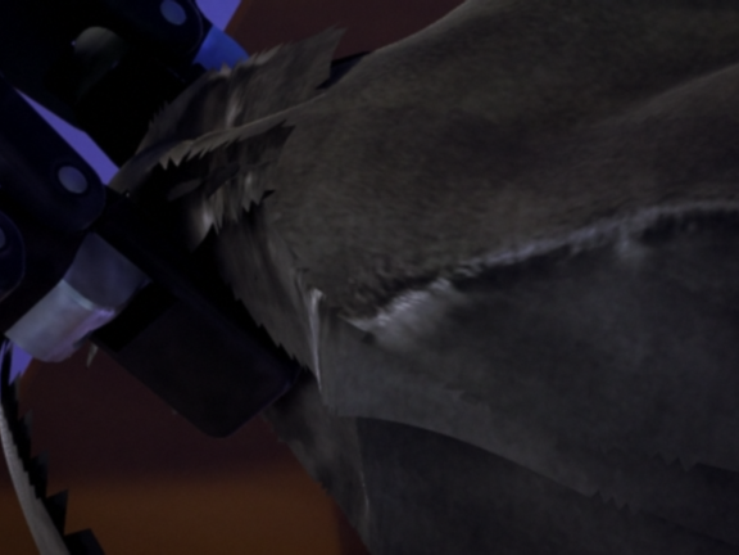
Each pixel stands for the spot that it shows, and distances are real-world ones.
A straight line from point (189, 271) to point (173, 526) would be 9 centimeters long.
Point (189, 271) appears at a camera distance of 54 centimeters.
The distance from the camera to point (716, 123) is 49 centimeters.
